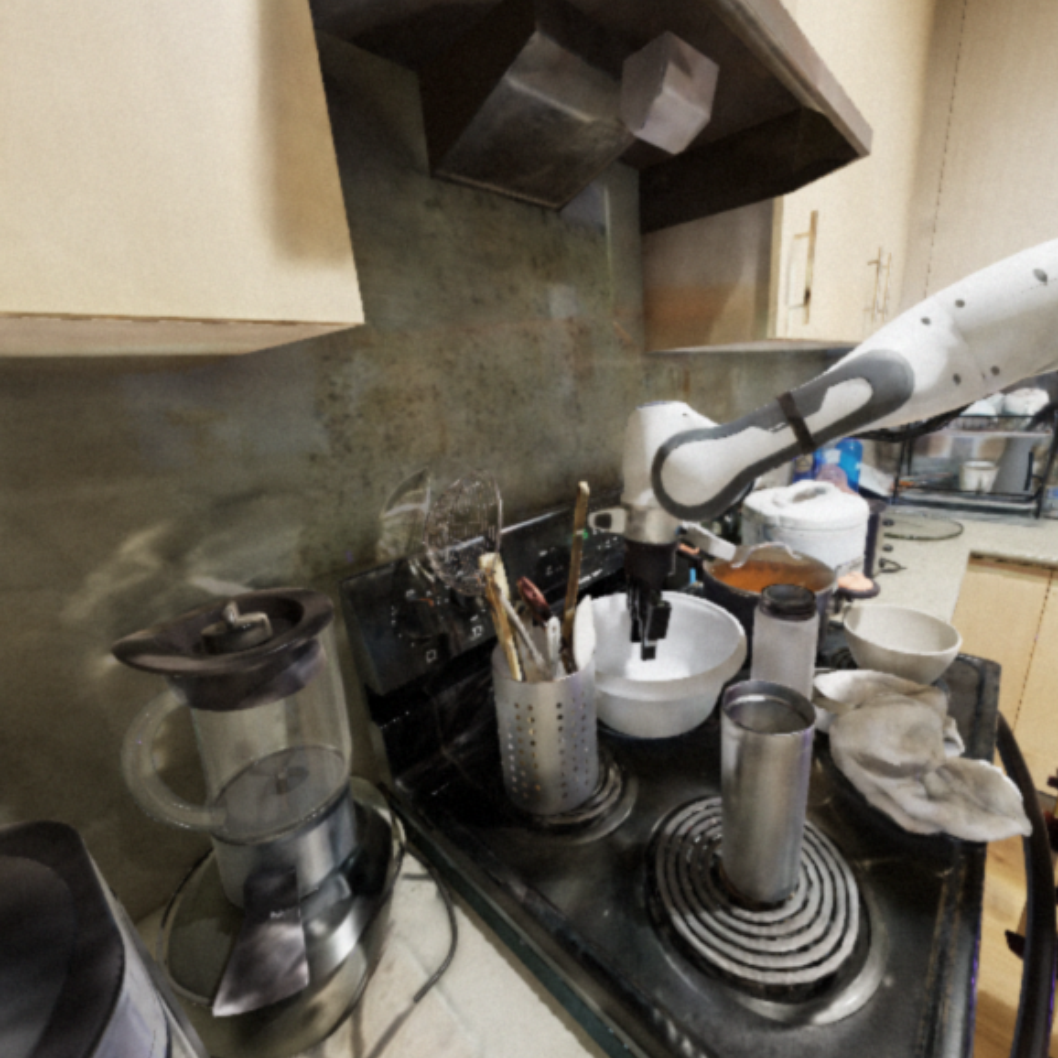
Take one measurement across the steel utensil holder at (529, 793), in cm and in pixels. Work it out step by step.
Physical span ≈ 11.2 cm
Edge pixels: (498, 728), (596, 725)
Span in pixels = √((596 - 498)² + (728 - 725)²) = 98 px
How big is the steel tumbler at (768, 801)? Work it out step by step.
Physical span ≈ 19.9 cm
Edge pixels: (768, 681), (768, 901)
Span in pixels = 901 - 681 = 220 px
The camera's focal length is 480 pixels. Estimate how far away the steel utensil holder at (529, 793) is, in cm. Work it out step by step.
Depth = focal length · physical span / span in pixels = 480 · 11.2 / 98 = 54.9 cm
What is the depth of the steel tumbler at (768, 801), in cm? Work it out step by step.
Depth = focal length · physical span / span in pixels = 480 · 19.9 / 220 = 43.4 cm
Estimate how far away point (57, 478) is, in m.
0.44
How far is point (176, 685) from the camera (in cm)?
38.1
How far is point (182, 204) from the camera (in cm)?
25.9
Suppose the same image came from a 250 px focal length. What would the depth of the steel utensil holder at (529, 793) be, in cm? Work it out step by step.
Depth = focal length · physical span / span in pixels = 250 · 11.2 / 98 = 28.6 cm
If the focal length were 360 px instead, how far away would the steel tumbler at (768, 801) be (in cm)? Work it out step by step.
Depth = focal length · physical span / span in pixels = 360 · 19.9 / 220 = 32.6 cm
